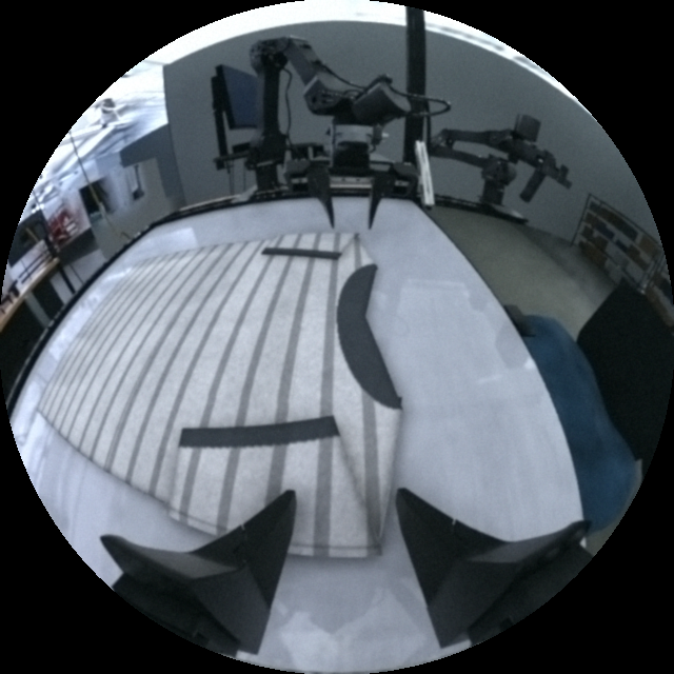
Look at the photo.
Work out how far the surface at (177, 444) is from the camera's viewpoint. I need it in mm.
116 mm
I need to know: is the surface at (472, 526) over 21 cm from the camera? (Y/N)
N
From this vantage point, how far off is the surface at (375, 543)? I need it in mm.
81 mm
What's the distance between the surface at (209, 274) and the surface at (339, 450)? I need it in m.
0.252 m
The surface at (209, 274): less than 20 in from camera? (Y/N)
Y
